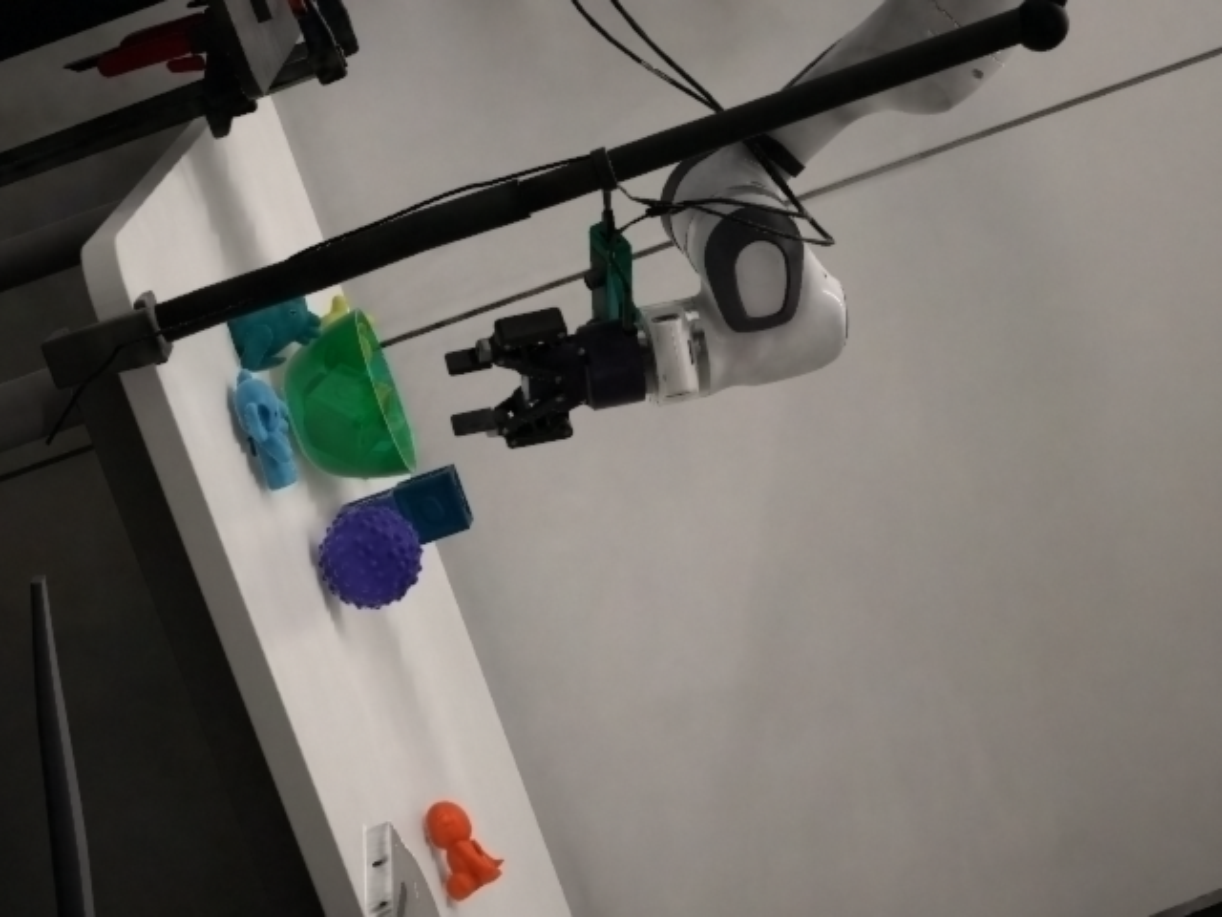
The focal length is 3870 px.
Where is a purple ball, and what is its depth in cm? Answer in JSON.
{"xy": [373, 556], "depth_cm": 315.1}
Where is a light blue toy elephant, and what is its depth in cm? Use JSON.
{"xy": [252, 394], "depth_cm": 300.7}
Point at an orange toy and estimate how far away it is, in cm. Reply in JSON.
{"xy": [476, 874], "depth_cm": 326.5}
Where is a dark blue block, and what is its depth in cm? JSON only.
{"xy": [419, 495], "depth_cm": 337.6}
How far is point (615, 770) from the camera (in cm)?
406.3
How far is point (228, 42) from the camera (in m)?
2.955
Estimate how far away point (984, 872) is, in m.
4.069
